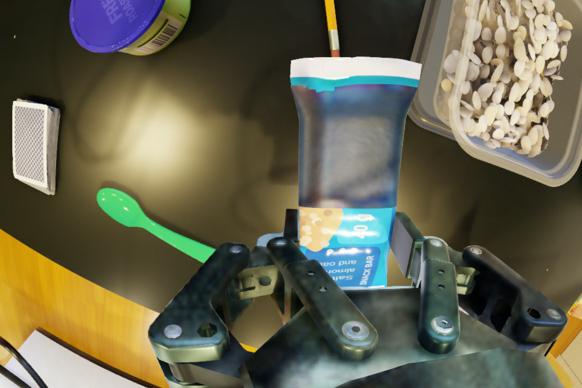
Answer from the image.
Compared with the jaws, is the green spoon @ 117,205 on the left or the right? Left
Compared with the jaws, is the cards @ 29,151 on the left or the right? Left
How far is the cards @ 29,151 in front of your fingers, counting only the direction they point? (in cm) Approximately 8.6 centimetres
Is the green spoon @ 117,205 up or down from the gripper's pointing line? Down
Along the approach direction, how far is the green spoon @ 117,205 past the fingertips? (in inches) Approximately 3.8 inches
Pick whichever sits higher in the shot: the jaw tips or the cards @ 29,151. The cards @ 29,151
